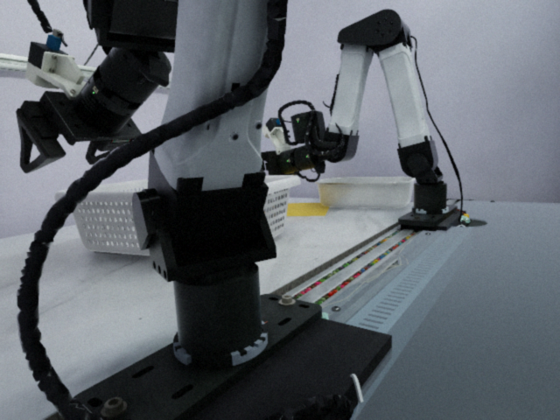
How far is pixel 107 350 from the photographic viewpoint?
0.32 metres

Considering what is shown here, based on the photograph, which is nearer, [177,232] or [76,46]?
[177,232]

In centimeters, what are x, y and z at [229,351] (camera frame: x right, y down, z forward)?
(-3.4, 9.6, 25.8)

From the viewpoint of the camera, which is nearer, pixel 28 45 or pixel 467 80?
pixel 28 45

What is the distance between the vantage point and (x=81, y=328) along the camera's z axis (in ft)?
1.20

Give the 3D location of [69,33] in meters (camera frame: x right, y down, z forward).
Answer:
(-0.524, -0.439, 0.942)

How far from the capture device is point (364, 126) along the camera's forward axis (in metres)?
1.16

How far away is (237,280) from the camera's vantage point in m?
0.26

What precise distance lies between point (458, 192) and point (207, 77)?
3.223 feet

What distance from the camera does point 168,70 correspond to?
1.291ft

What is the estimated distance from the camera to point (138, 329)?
357 millimetres

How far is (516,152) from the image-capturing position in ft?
3.08

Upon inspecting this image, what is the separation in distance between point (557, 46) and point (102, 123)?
98.0cm

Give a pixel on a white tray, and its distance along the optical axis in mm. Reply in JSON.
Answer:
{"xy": [374, 185], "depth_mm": 939}

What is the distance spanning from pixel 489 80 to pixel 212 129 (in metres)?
0.96

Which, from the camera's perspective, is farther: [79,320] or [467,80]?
[467,80]

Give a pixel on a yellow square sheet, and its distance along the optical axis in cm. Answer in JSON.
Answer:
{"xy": [294, 207], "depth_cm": 102.5}

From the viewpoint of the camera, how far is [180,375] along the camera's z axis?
0.818 feet

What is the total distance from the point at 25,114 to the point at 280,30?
344 millimetres
